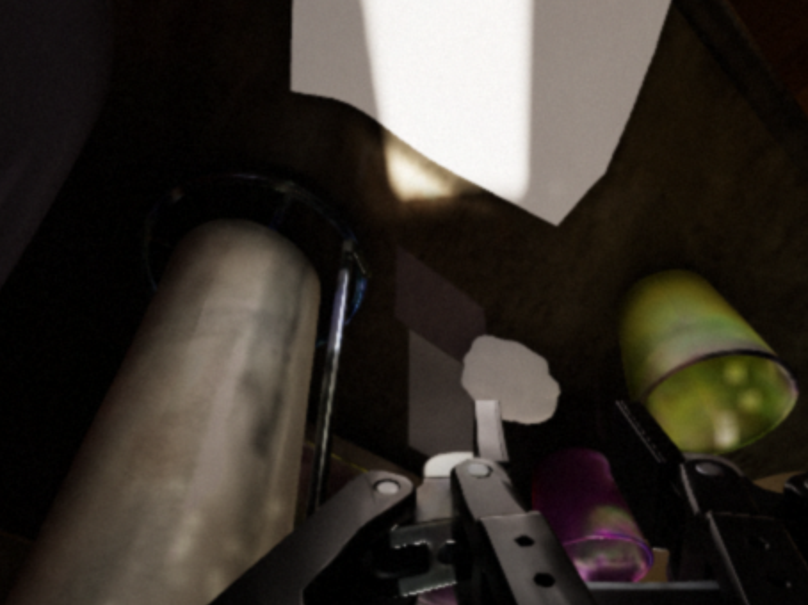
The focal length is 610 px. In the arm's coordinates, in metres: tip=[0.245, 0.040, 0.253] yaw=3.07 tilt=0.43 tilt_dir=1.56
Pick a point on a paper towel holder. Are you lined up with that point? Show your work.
Paper towel holder: at (294, 191)
Spot straight below the gripper: (491, 152)
Error right in the image ≈ -0.100 m
Error up in the image ≈ -0.016 m
Image right, in the arm's axes = (cos(yaw), sin(yaw)) = (cos(3.07), sin(3.07)) = (-0.997, 0.072)
Image up, in the arm's axes = (-sin(yaw), cos(yaw)) = (-0.072, -0.997)
Move = error right · image right + error up · image up = -0.100 · (-0.997, 0.072) + (-0.016) · (-0.072, -0.997) = (0.101, 0.009) m
Target = tip + move = (0.245, 0.040) + (0.101, 0.009) = (0.346, 0.049) m
Length of the move = √(0.101² + 0.009²) = 0.101 m
Lined up (within 0.02 m)? 0.101 ≥ 0.02, so no
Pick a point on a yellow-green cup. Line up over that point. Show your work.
Yellow-green cup: at (700, 379)
Spot straight below the gripper: (491, 152)
Error right in the image ≈ 0.130 m
Error up in the image ≈ -0.131 m
Image right, in the arm's axes = (cos(yaw), sin(yaw)) = (cos(3.07), sin(3.07)) = (-0.997, 0.072)
Image up, in the arm's axes = (-sin(yaw), cos(yaw)) = (-0.072, -0.997)
Move = error right · image right + error up · image up = 0.130 · (-0.997, 0.072) + (-0.131) · (-0.072, -0.997) = (-0.120, 0.140) m
Target = tip + move = (0.245, 0.040) + (-0.120, 0.140) = (0.125, 0.180) m
Length of the move = √((-0.120)² + 0.140²) = 0.184 m
Lined up before moving (within 0.02 m)? 0.184 ≥ 0.02, so no
